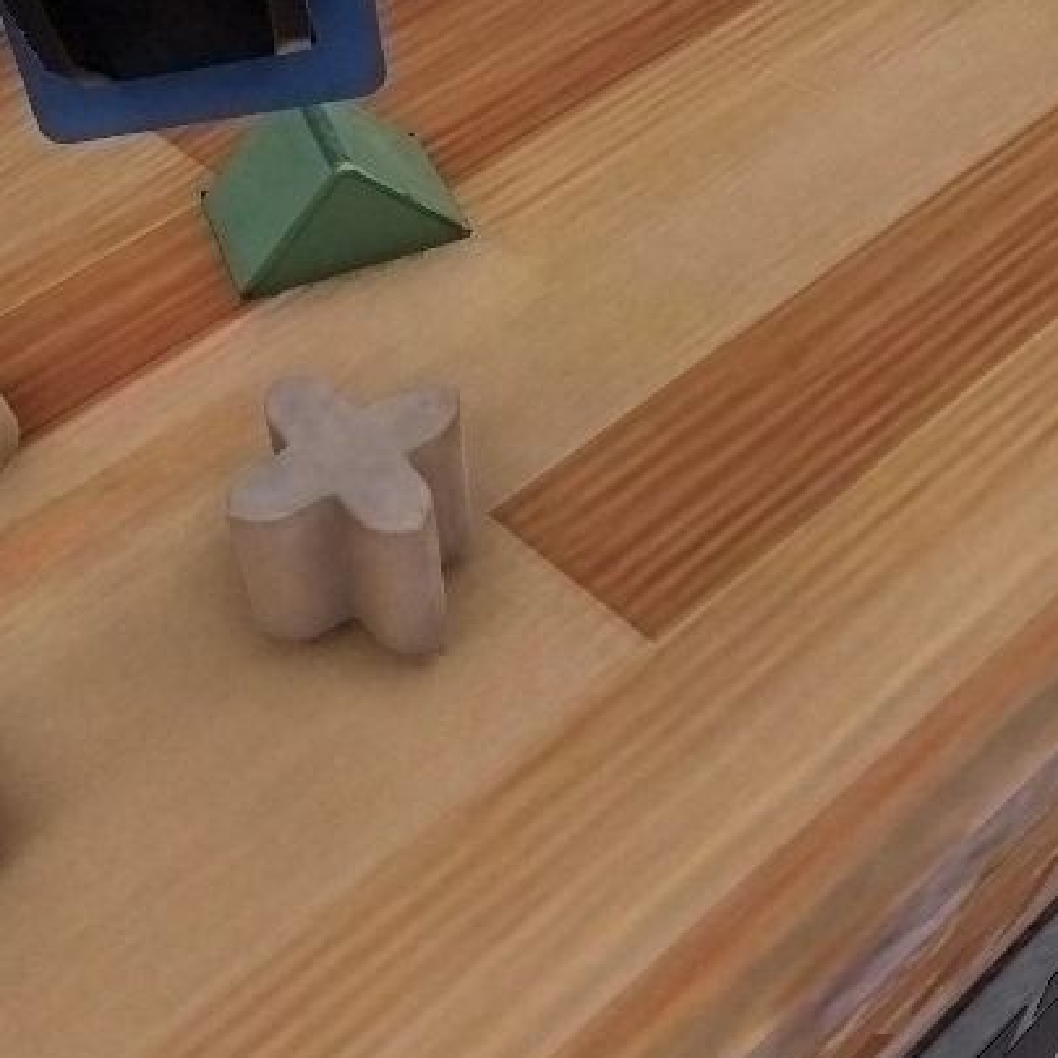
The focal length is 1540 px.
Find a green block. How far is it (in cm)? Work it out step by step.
Position in the image: (301, 202)
Opposite edges: (209, 220), (428, 157)
Size in pixels = sqrt((428 - 209)^2 + (220 - 157)^2) = 228 px
Real size: about 3.9 cm
Distance from the camera = focal length * real size / size in pixels = 1540 * 3.9 / 228 = 26.3 cm
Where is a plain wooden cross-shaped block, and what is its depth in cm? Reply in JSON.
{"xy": [385, 536], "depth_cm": 18.0}
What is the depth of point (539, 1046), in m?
0.16
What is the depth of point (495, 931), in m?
0.17
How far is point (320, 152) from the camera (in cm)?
24.4
